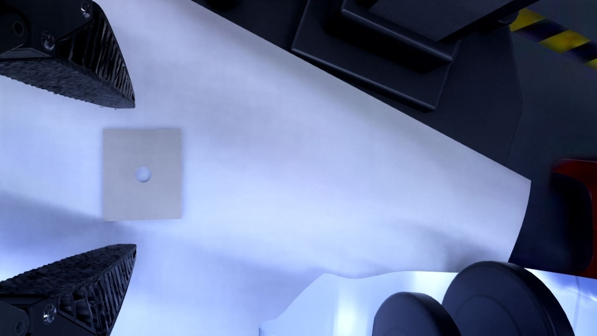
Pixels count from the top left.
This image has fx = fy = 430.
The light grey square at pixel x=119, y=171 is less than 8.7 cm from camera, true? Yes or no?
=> no
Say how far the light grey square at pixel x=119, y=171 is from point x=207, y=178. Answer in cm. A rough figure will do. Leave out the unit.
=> 4
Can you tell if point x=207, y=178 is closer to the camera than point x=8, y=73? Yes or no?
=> no
